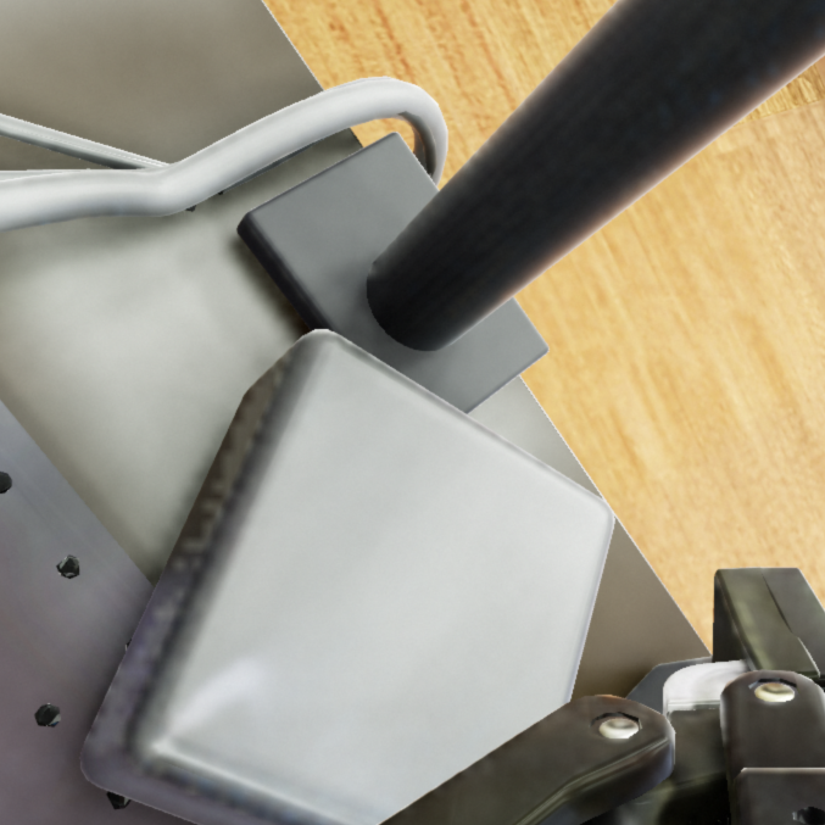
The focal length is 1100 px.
Query: Relative to the TCP, is the rounded rectangular box at <336, 612> off to the right? True or false?
Result: False.
Query: Would the gripper still be short of the spot at <169, 765> after advancing 3 inches in the direction it points? True or false?
Result: False.
Query: How should the TCP move, along its own three axes, to reach the spot at <464, 338>, in inches?
Result: Left 2.1 inches, up 0.5 inches, forward 7.1 inches.
